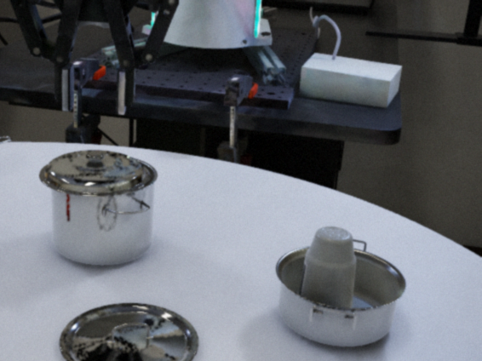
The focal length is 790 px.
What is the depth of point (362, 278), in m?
0.648
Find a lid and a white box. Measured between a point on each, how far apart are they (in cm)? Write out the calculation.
Lid: pixel (110, 175), depth ≈ 65.4 cm
White box: pixel (324, 81), depth ≈ 102.1 cm
Difference in the image plane ≈ 26.9 cm
Depth difference = 102.1 - 65.4 = 36.7 cm
Straight-line distance = √(difference in the image plane² + depth difference²) = √(26.9² + 36.7²) = 45.5 cm
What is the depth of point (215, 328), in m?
0.597
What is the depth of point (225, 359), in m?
0.561
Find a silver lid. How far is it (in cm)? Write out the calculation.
Position in the image: (149, 332)
Edges: (58, 343), (199, 343)
Size in the image = 199 - 58 = 141 px
Actual size ≈ 10.0 cm
Depth = focal length × actual size / size in the image = 790 × 10.0 / 141 = 56.0 cm
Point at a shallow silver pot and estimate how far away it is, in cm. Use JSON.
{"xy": [382, 295], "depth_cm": 63.4}
